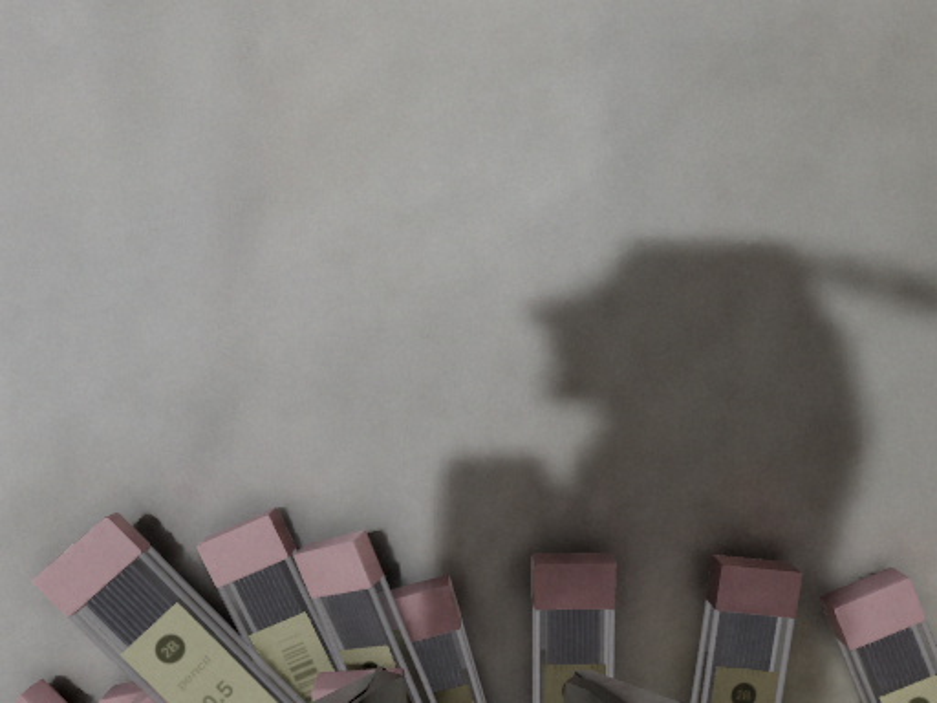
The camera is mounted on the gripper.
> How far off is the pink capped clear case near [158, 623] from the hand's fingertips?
7.0 cm, roughly.
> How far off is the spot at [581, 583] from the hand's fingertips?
3.4 cm, roughly.
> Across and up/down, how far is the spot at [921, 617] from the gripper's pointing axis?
The gripper should go 9.8 cm to the right and 1.2 cm down.
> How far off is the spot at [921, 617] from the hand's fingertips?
10.1 cm, roughly.
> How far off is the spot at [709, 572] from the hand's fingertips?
6.1 cm, roughly.
